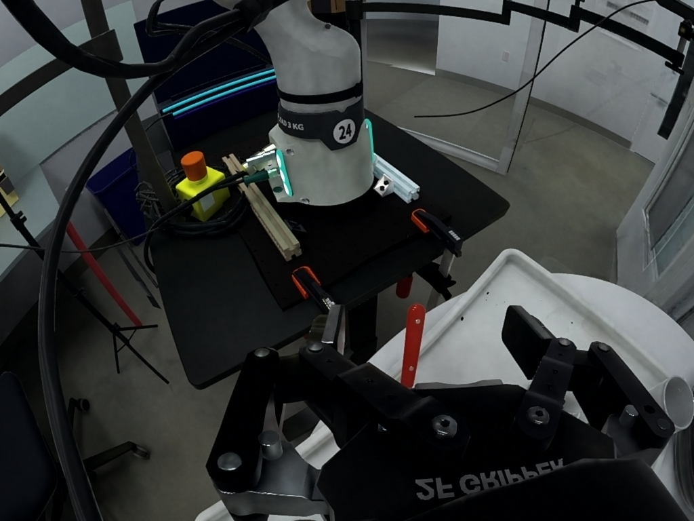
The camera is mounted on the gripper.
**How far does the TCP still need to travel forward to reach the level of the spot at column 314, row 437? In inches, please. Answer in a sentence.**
Projected onto the approach axis, the distance from the fingertips to the spot at column 314, row 437 comes to 3.9 in.

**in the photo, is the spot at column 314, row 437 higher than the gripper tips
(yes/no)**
No.

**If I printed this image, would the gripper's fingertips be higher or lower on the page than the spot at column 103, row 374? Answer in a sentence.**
In the image, the gripper's fingertips appear higher than the spot at column 103, row 374.

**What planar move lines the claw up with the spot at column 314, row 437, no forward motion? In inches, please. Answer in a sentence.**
Depth aside, aligning with the spot at column 314, row 437 needs a move of 3.4 in left and 8.6 in down.

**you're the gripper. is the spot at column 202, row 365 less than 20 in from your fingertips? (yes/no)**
yes

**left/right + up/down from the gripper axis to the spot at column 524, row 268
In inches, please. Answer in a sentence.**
The in-plane displacement from the gripper axis to the spot at column 524, row 268 amounts to 9.7 in right and 3.2 in down.

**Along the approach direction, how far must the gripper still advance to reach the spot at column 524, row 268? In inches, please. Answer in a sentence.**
The approach-axis offset between the TCP and the spot at column 524, row 268 is 13.1 in.

